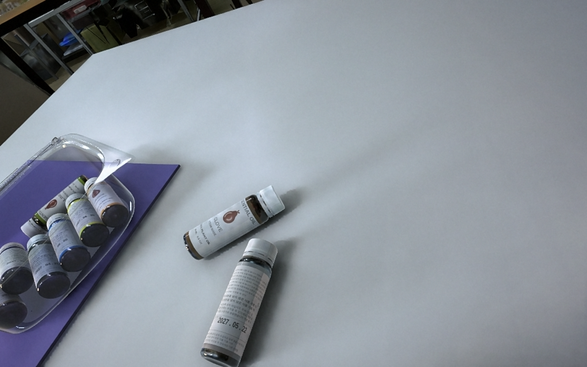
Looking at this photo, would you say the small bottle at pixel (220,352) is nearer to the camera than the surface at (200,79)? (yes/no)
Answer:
yes
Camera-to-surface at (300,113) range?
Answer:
The photo places the surface at (300,113) at a depth of 14.4 in.
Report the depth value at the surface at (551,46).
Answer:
Seen from the camera, the surface at (551,46) lies at a depth of 11.6 in.
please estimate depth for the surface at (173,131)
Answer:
The camera sees the surface at (173,131) at a depth of 17.4 in.
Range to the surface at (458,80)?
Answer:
As far as I can tell, the surface at (458,80) is 12.2 in from the camera.
